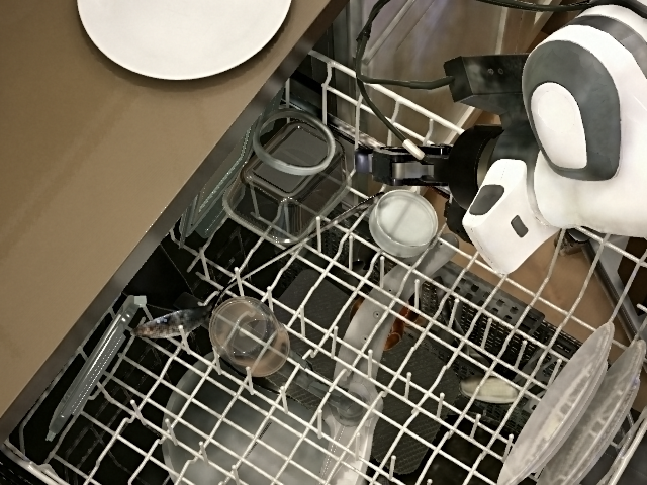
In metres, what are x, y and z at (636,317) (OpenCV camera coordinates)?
(0.467, 0.112, 2.008)

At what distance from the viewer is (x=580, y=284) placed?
2106 millimetres

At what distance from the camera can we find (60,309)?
113.5cm

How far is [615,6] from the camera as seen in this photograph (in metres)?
1.018

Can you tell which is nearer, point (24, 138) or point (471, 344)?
point (24, 138)

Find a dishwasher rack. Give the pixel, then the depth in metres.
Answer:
[364, 337], 1.481 metres

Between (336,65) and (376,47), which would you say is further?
(376,47)

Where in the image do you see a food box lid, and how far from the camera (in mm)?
(57, 423), 1297 mm

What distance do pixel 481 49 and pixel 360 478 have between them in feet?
2.476

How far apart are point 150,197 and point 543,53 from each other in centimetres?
37.5

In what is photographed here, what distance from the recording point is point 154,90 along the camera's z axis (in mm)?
1219

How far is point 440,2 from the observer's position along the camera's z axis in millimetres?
1623

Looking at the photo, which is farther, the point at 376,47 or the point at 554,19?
the point at 554,19

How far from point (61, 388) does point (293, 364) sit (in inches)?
23.53

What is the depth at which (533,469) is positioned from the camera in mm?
1263

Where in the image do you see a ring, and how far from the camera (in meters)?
[321,127], 1.483 meters

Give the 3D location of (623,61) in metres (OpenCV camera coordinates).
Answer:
(0.218, -0.132, 0.979)

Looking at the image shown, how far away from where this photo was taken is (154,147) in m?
1.195

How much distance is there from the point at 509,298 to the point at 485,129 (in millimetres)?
480

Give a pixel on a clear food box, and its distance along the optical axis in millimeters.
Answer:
[256, 185], 1428 millimeters

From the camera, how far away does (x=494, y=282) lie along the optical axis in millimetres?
2113
